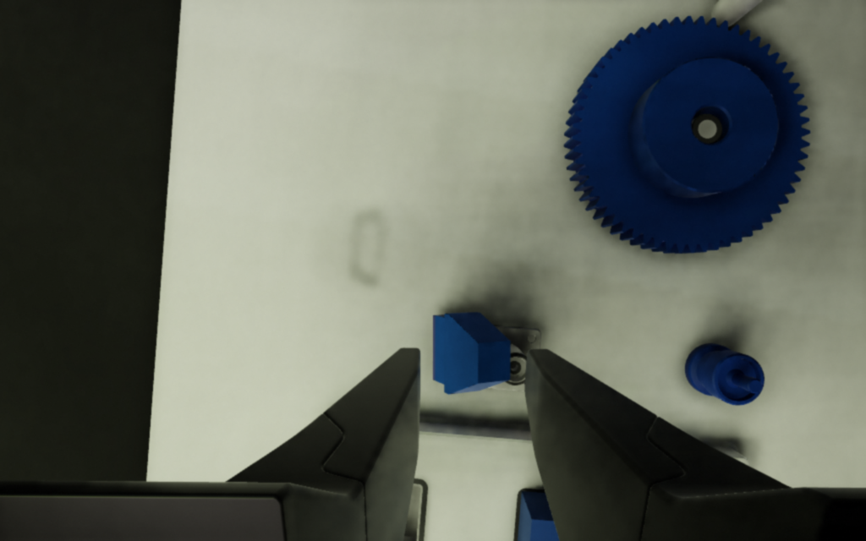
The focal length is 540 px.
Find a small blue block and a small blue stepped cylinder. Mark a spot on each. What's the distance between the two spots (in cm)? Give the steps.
Small blue block: pixel (462, 353), depth ≈ 13.3 cm
Small blue stepped cylinder: pixel (702, 367), depth ≈ 14.5 cm
Offset across the image ≈ 6.6 cm
Depth offset = 14.5 - 13.3 = 1.2 cm
Total distance = sqrt(offset across the image^2 + depth offset^2) = sqrt(6.6^2 + 1.2^2) = 6.7 cm
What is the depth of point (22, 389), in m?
0.16
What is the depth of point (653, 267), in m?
0.15
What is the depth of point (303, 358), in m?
0.15
